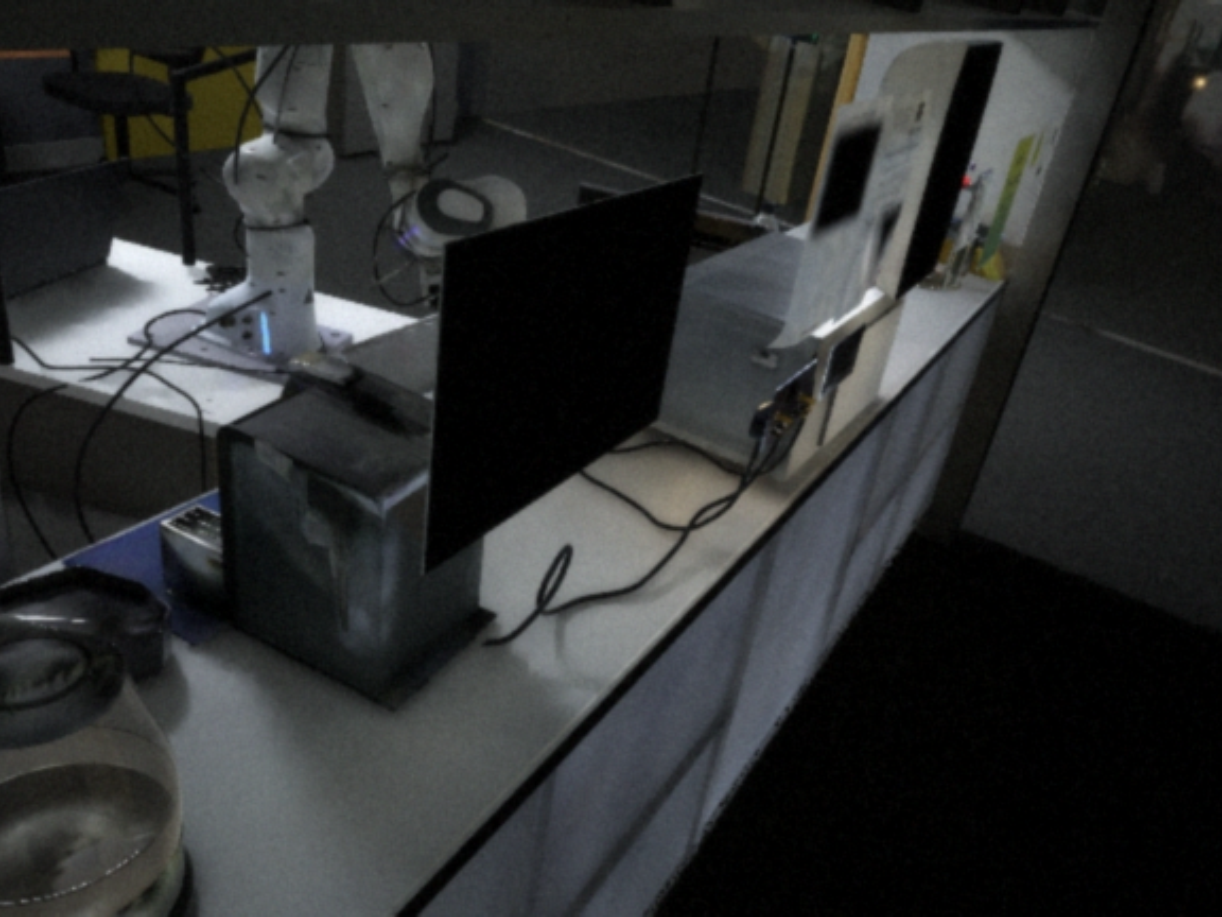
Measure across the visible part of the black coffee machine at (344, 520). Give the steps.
True size ≈ 30.1 cm
Edge pixels: (216, 453), (479, 591)
Apparent size = √((479 − 216)² + (591 − 453)²) = 297 px
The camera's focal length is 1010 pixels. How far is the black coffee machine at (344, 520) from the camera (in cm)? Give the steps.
Depth = focal length × true size ÷ apparent size = 1010 × 30.1 ÷ 297 = 102.4 cm
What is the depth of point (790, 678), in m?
2.17
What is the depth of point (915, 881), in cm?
207.4
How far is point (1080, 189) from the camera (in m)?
2.71
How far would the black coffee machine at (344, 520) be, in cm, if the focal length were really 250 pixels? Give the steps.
Depth = focal length × true size ÷ apparent size = 250 × 30.1 ÷ 297 = 25.3 cm
